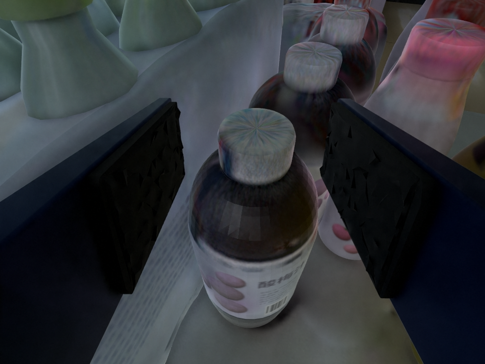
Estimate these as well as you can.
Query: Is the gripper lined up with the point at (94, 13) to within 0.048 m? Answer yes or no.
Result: No
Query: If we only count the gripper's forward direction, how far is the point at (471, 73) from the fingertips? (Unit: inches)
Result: 2.3 in
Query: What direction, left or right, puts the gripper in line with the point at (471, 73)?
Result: Right
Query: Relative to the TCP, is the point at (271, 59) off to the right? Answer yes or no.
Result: Yes
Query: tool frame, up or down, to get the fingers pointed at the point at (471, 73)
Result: Up
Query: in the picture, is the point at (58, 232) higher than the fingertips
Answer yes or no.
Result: No
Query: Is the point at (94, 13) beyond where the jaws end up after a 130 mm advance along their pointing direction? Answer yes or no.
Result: No
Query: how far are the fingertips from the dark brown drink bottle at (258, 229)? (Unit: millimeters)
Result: 42 mm
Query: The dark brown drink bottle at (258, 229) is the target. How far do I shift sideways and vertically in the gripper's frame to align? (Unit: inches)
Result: Right 0.1 in, down 1.6 in
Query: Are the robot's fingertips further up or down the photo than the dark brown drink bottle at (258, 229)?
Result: Up
